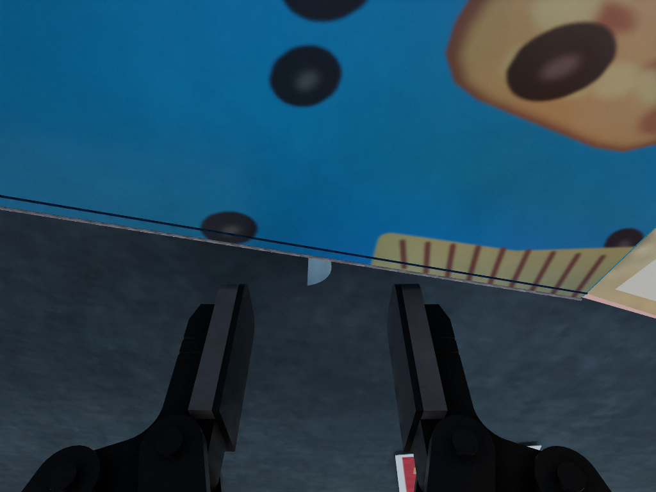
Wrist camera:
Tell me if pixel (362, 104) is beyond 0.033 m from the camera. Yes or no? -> yes
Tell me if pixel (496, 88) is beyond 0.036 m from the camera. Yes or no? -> yes
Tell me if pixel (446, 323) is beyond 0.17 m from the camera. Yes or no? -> no
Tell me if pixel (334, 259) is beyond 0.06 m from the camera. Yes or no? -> yes
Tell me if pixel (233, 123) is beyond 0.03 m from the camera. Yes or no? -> yes
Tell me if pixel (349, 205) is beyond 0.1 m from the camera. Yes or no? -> no
